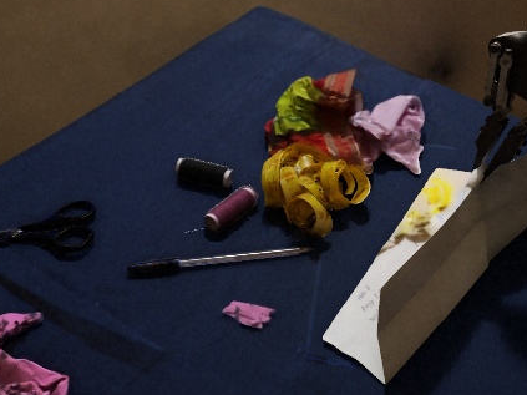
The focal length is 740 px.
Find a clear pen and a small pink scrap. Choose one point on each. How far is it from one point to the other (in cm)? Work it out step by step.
Clear pen: pixel (270, 254), depth ≈ 66.8 cm
Small pink scrap: pixel (254, 317), depth ≈ 62.1 cm
Difference in the image plane ≈ 4.7 cm
Depth difference = 66.8 - 62.1 = 4.7 cm
Total distance = sqrt(difference in the image plane^2 + depth difference^2) = sqrt(4.7^2 + 4.7^2) = 6.6 cm
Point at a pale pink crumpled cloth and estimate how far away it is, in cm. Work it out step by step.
Location: (390, 131)
Opposite edges: (352, 131), (421, 134)
Apparent size = sqrt((421 - 352)^2 + (134 - 131)^2) = 69 px
Real size ≈ 7.5 cm
Depth = focal length * real size / apparent size = 740 * 7.5 / 69 = 80.4 cm
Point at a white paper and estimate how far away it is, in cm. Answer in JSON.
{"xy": [435, 249], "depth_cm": 59.0}
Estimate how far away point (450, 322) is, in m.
0.64
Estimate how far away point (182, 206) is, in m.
0.71
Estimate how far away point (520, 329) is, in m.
0.64
